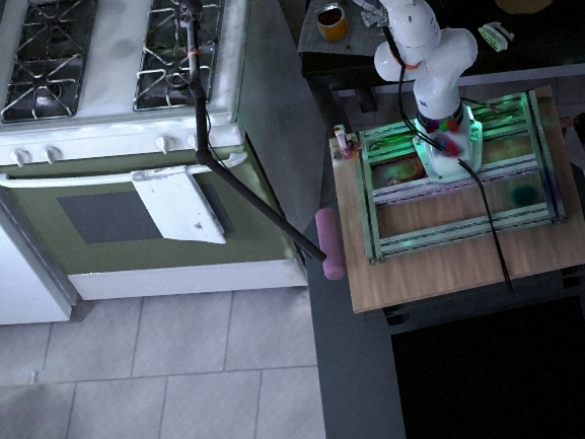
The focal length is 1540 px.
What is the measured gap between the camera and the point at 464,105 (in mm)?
4032

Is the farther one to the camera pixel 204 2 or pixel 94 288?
pixel 94 288

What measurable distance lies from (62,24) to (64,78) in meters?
0.181

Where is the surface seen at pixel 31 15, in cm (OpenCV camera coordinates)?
(-76.9, -60.2, 456.8)

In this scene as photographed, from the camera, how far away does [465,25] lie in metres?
4.336

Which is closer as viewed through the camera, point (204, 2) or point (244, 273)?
point (204, 2)

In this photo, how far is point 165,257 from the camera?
4.727 m

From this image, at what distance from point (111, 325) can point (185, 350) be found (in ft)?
0.933

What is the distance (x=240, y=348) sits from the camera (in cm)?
481.3

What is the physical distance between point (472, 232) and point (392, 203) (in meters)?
0.250

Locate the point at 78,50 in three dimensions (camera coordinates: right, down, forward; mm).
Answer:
(-616, -488, 4458)

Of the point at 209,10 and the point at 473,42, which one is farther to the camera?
the point at 209,10

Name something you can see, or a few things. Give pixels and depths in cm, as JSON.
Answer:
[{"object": "green white brush", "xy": [499, 40], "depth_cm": 422.9}, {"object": "white towel", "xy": [189, 221], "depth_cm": 446.4}]

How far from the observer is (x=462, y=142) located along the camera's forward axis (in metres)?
3.983

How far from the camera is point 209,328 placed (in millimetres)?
4882

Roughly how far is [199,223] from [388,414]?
917 millimetres

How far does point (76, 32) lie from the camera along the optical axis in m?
4.499

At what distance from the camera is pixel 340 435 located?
3871 mm
